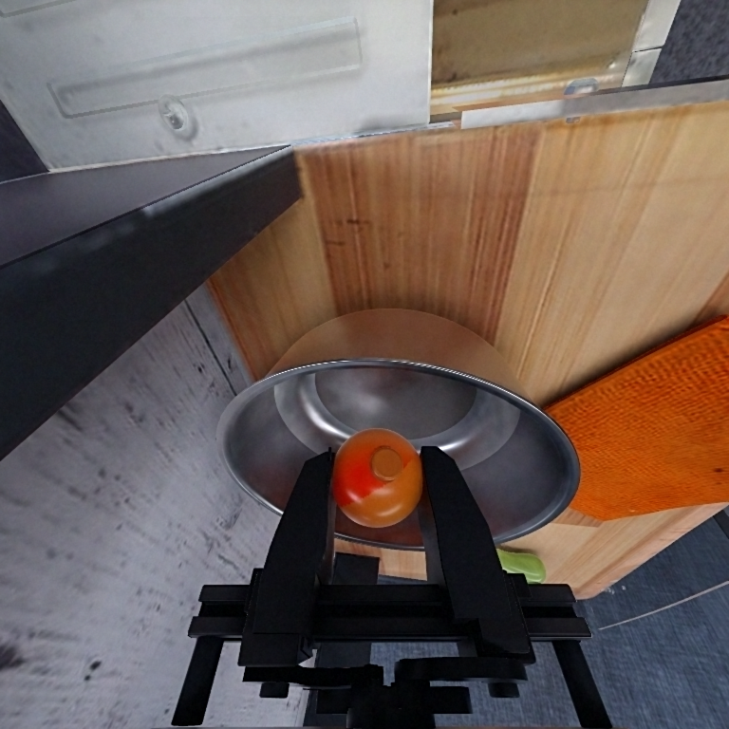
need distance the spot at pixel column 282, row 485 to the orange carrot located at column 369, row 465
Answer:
~6.3 centimeters
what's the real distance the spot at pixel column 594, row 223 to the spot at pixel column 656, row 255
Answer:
~2.2 centimeters
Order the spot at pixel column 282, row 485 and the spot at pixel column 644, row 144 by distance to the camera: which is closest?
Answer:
The spot at pixel column 644, row 144
